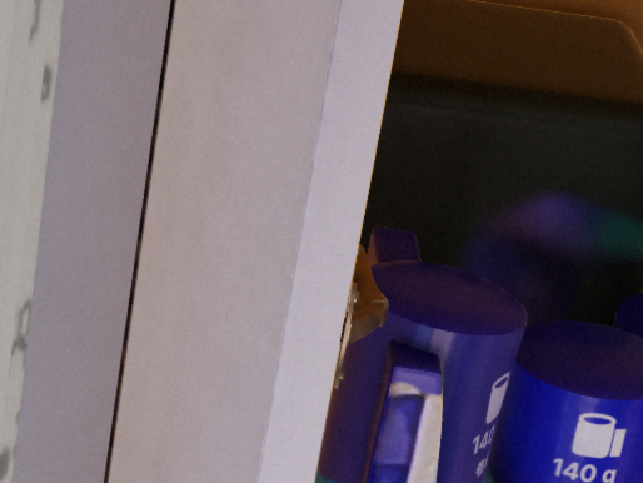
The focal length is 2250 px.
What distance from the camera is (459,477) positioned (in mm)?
1294

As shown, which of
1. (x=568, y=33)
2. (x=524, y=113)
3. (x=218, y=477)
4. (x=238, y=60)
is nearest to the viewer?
(x=238, y=60)

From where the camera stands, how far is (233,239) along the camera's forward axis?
3.828 ft

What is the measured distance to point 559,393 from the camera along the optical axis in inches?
52.55

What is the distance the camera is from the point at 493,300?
1.30 meters

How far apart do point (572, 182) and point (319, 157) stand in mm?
814

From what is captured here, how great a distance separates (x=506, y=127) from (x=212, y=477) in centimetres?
37.6

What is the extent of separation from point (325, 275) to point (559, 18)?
953mm

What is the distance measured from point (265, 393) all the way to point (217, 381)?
0.03 meters

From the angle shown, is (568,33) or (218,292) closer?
(218,292)

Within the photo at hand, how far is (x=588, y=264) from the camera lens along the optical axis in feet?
5.01

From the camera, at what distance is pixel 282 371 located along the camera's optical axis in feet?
2.41

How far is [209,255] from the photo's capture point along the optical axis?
1170 mm

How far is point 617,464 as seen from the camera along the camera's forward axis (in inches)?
53.18

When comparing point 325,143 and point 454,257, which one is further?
point 454,257

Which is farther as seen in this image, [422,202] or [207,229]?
[422,202]

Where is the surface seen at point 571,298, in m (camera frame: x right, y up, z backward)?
(0.170, -0.039, -1.537)

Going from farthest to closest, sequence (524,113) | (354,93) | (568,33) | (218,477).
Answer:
(568,33) > (524,113) > (218,477) > (354,93)

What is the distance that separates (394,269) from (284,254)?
0.520ft

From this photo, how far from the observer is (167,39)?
5.617 feet

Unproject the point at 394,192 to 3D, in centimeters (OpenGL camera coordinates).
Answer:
(4.9, 3.3, -149.9)

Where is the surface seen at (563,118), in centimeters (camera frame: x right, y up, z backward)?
(15.9, 8.1, -148.5)

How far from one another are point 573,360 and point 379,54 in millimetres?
691
